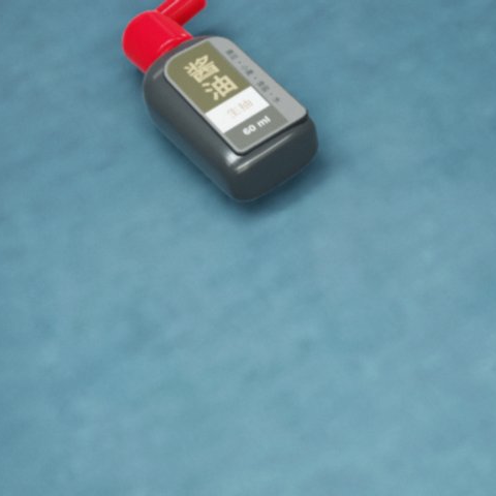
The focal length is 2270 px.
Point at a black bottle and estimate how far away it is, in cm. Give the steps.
Location: (267, 147)
Edge pixels: (188, 158), (268, 73)
Span in pixels = sqrt((268 - 188)^2 + (158 - 73)^2) = 117 px
Physical span: about 5.0 cm
Distance = focal length * physical span / span in pixels = 2270 * 5.0 / 117 = 97.0 cm
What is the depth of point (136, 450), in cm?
90.1
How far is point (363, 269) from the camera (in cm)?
94.1
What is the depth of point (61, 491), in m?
0.893
